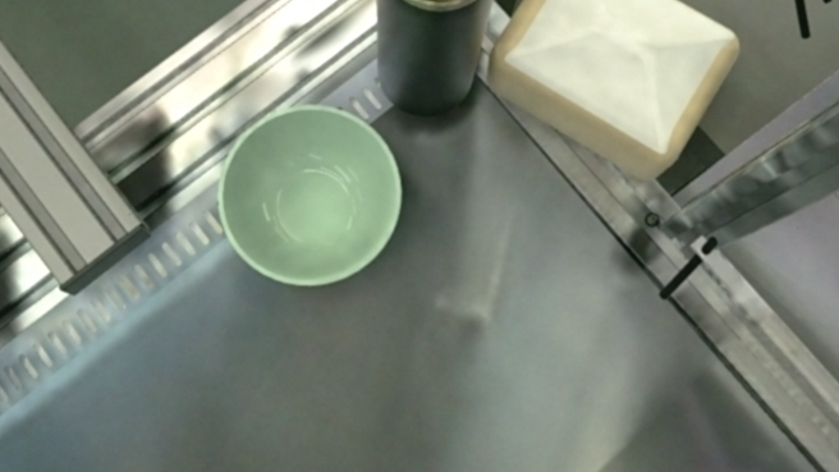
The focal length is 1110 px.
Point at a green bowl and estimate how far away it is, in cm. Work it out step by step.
Position in the image: (273, 191)
Opposite edges: (217, 195), (401, 195)
Apparent size = 401 - 217 = 184 px
Real size: about 11.0 cm
Distance = focal length * real size / apparent size = 1110 * 11.0 / 184 = 66.4 cm
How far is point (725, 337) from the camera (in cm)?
69.4
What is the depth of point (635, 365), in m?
0.689
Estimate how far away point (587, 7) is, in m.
0.652
